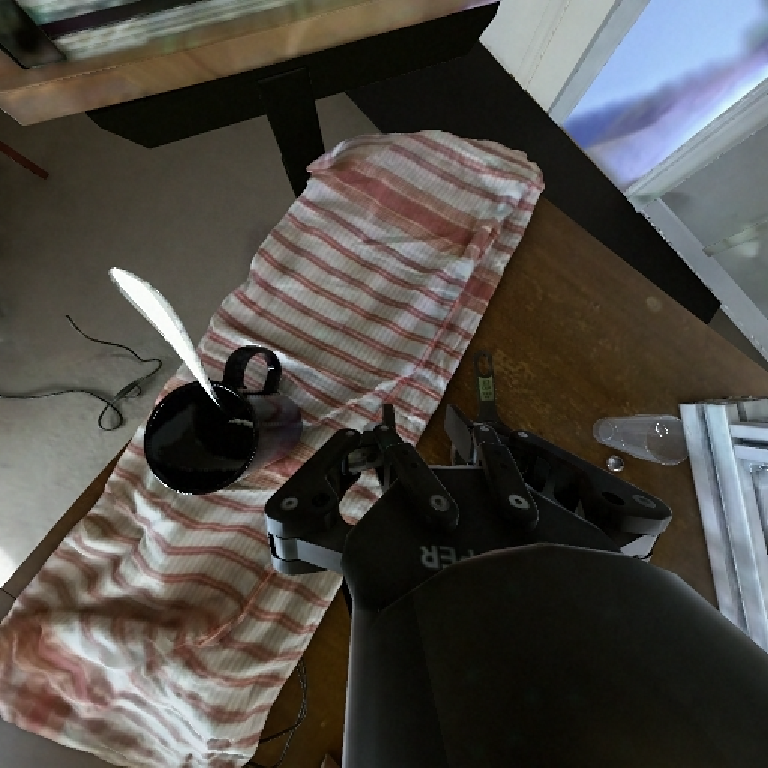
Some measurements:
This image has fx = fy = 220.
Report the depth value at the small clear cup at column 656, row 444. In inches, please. Approximately 10 inches
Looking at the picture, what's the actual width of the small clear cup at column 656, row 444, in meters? Approximately 0.05 meters
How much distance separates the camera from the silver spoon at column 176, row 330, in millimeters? Approximately 131 millimeters
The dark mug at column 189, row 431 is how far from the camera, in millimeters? Approximately 197 millimeters
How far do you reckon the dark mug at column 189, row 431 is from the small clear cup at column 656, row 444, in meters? Approximately 0.48 meters
